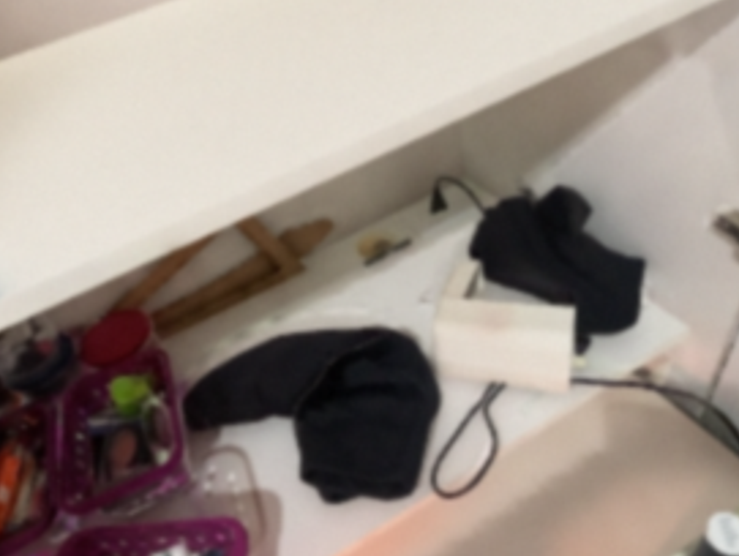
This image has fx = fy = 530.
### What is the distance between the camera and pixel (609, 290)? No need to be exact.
62 cm.

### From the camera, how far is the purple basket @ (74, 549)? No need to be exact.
50 cm.

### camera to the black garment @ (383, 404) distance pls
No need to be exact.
58 cm.

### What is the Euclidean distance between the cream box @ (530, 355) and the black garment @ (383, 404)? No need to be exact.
17 cm.

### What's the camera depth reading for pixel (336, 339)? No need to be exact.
67 cm.

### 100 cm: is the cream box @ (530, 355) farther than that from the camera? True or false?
False.

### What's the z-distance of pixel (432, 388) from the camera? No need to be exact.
62 cm.

